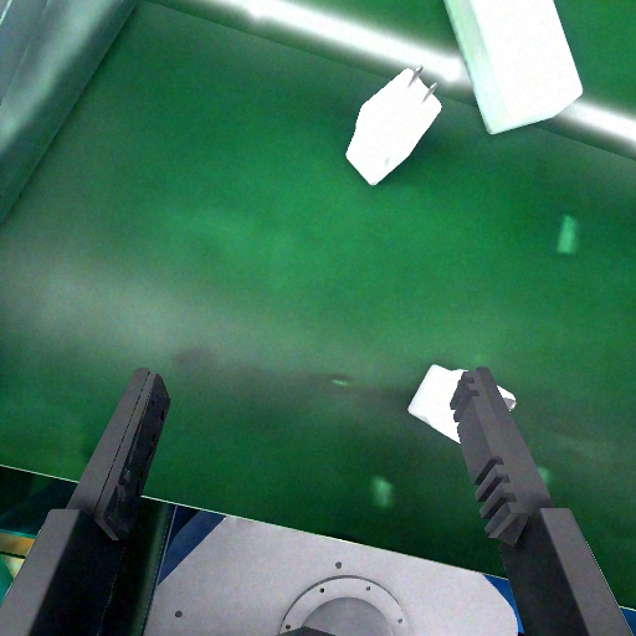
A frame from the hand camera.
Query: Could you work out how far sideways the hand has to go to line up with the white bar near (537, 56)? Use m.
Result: I'd say 0.158 m to the right.
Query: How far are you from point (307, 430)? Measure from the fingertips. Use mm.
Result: It's 181 mm.
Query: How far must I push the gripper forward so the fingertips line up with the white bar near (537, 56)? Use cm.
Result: Looks like 26.2 cm.
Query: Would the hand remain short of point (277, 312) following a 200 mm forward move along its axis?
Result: no
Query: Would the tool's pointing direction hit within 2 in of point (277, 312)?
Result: no
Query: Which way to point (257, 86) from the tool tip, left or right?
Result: Going by the photo, left.
